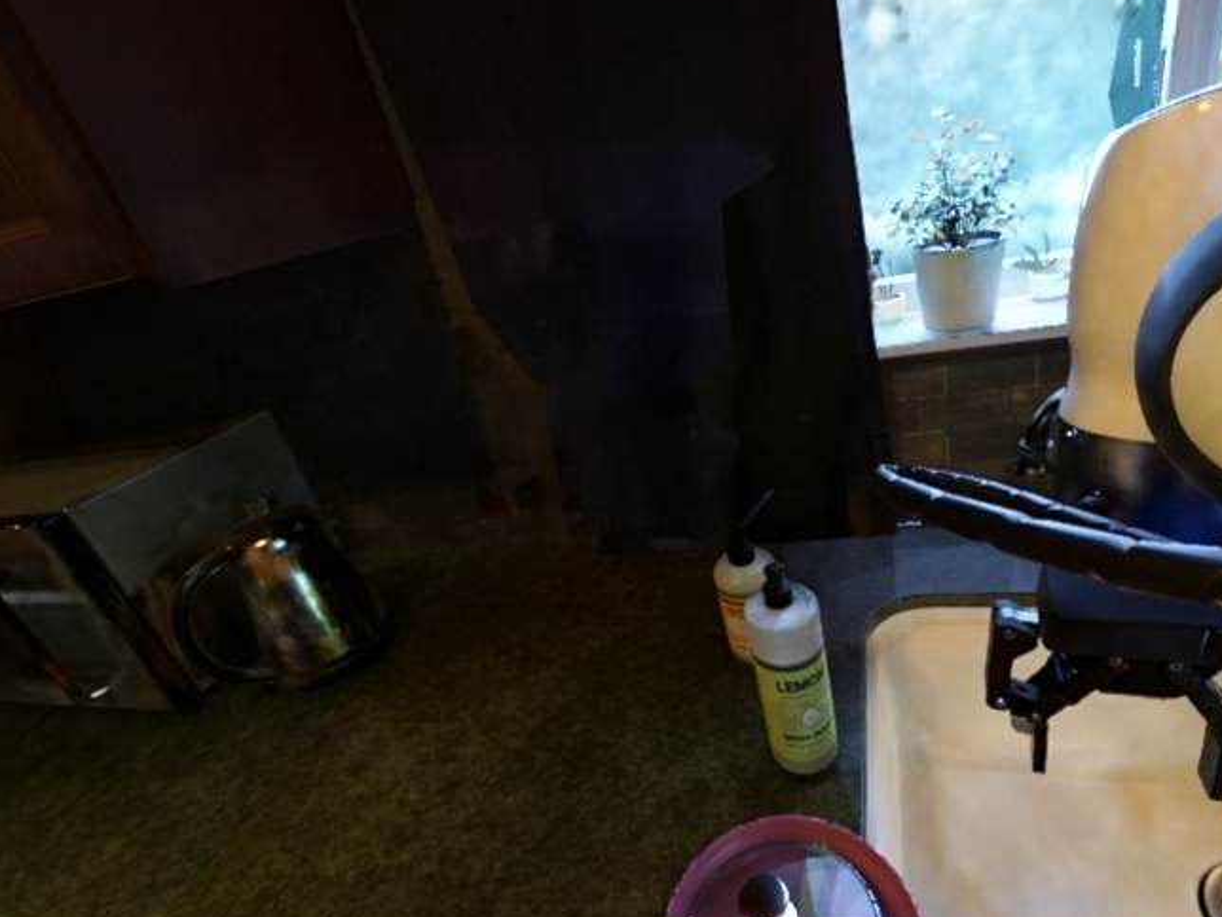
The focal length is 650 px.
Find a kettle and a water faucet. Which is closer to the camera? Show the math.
Kettle: at (274, 551), depth: about 78.3 cm
Water faucet: at (1033, 462), depth: about 57.7 cm
Depths: 57.7 < 78.3
Answer: water faucet
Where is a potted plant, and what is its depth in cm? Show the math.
Location: (964, 297)
Edge pixels: (890, 213), (1005, 245)
Span in pixels = sqrt((1005 - 890)^2 + (245 - 213)^2) = 119 px
Real span: about 12.6 cm
Depth = focal length * real span / span in pixels = 650 * 12.6 / 119 = 68.8 cm
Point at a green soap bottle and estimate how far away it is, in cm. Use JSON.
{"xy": [788, 684], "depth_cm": 53.4}
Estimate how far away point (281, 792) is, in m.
0.702
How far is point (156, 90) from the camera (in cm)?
53.9
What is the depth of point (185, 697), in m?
0.847
